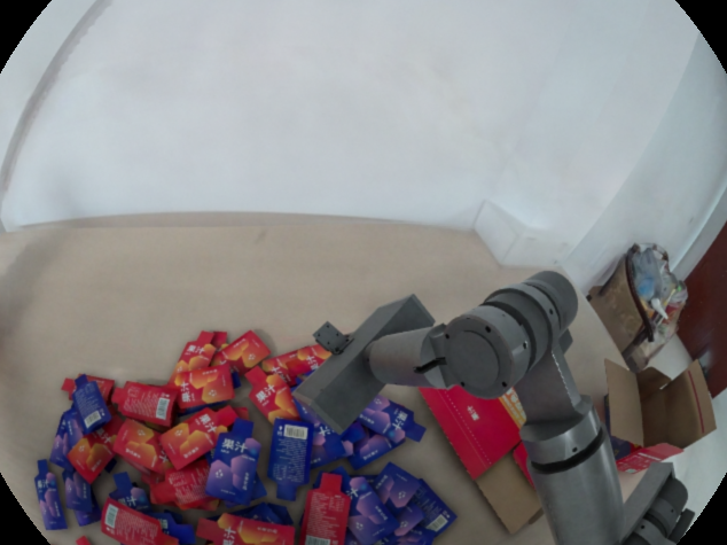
**Question:** Distance from camera to the red pouch near <267, 396>: does it exceed 33 in? Answer yes or no.
**Answer:** No.

**Question:** Measure the straight-line distance from the point at <357, 492> to the red pouch near <267, 396>. Use inches. A rough figure will do. Just the number.
**Answer:** 8

**Question:** In the actual world, the blue pouch near <397, 418> is how far from the cardboard box near <646, 413>? Use inches. A rough figure will do. Just the number.
**Answer:** 31

**Question:** Is the blue pouch near <397, 418> more than 40 in from where the picture was taken? Answer yes or no.
**Answer:** No.

